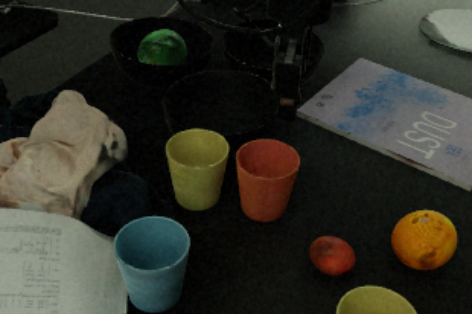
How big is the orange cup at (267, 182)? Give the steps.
True span ≈ 10.2 cm
Edge pixels: (267, 138), (267, 220)
Apparent span = 220 − 138 = 82 px
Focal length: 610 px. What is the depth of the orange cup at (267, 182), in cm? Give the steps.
Distance from the camera = focal length × true span / apparent span = 610 × 10.2 / 82 = 75.9 cm
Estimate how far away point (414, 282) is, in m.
0.715
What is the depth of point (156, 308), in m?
0.652
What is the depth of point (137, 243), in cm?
66.7
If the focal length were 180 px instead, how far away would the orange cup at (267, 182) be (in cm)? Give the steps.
Distance from the camera = focal length × true span / apparent span = 180 × 10.2 / 82 = 22.4 cm
